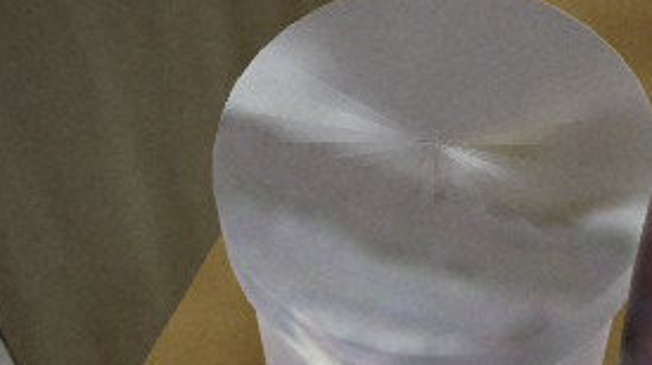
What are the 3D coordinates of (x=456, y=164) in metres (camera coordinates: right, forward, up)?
(0.020, 0.229, 0.003)

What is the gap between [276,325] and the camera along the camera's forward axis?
0.231 metres

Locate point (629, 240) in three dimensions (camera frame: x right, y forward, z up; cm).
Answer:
(4.6, 22.0, -0.9)

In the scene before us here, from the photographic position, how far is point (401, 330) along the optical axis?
0.702ft

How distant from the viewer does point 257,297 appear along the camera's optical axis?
0.755 feet

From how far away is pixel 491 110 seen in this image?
235 millimetres

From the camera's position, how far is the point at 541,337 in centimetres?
21.7

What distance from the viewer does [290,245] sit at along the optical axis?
223 millimetres

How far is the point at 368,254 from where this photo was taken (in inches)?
8.70

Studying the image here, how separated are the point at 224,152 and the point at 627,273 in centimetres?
6.6

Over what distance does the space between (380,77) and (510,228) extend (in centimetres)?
3.6

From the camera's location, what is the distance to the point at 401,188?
0.228m
